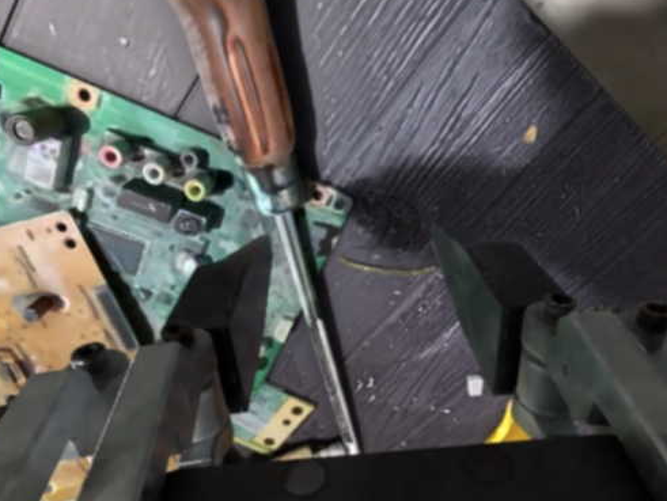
<question>distance from the point at (637,174) to the long screwdriver @ (220,7)?</question>
<answer>17.0cm</answer>
<question>From where the camera stands, is the long screwdriver @ (220,7) or the point at (59,479) closer?</question>
<answer>The long screwdriver @ (220,7)</answer>
<question>Would you say the point at (264,444) or the point at (637,174) is farther from the camera?</question>
<answer>The point at (264,444)</answer>
